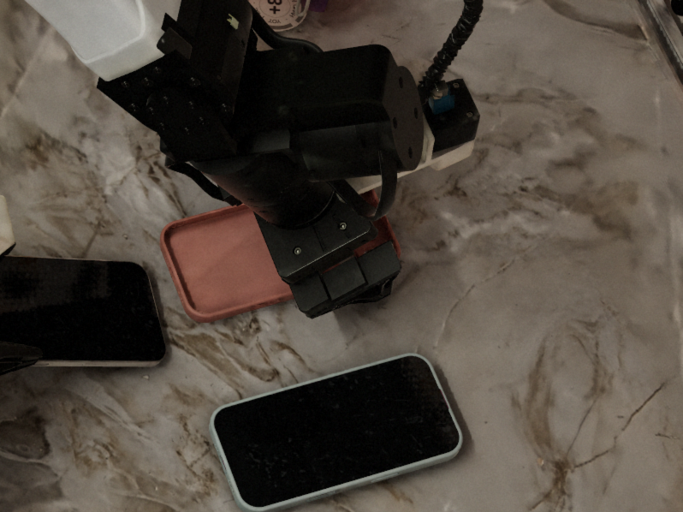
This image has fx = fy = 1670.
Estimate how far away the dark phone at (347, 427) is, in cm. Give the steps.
Real size ≈ 14.5 cm
Edges: (227, 462), (444, 399)
Size in pixels = √((444 − 227)² + (462 − 399)²) = 226 px
Depth = focal length × real size ÷ size in pixels = 1670 × 14.5 ÷ 226 = 107.1 cm
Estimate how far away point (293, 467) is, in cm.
102.9
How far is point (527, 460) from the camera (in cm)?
105.5
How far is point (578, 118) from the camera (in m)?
1.169
